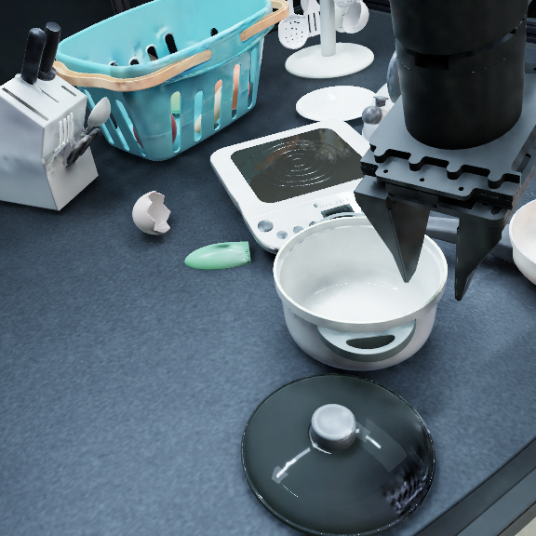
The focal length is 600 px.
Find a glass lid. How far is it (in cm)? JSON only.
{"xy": [313, 468], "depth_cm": 34.8}
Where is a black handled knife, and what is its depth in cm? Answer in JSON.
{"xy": [33, 43], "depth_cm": 56.4}
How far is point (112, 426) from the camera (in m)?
0.41
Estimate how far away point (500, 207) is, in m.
0.29
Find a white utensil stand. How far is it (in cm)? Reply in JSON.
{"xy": [324, 63], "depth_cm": 83.3}
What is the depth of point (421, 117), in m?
0.30
